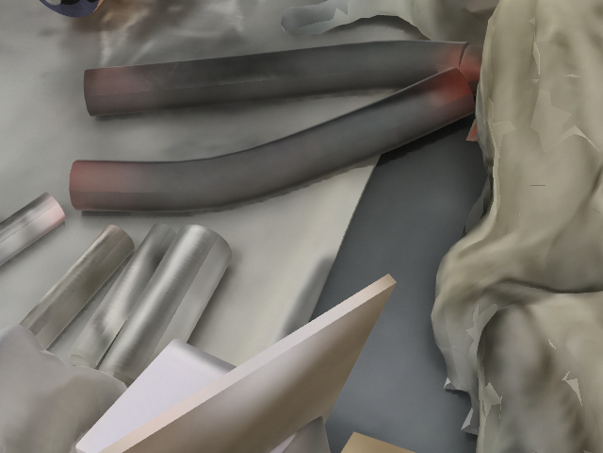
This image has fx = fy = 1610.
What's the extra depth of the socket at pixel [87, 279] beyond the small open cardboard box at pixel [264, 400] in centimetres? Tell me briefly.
Roughly 13.8 cm.

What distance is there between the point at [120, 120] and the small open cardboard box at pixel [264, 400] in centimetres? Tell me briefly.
I'd say 20.2 cm.

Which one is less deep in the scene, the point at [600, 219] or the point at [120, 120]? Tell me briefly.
The point at [600, 219], by the look of it.

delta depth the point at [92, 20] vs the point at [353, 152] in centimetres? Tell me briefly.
The point at [92, 20] is 7.0 cm farther back.

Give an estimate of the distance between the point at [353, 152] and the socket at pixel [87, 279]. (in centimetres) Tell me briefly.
My estimate is 7.5 cm.

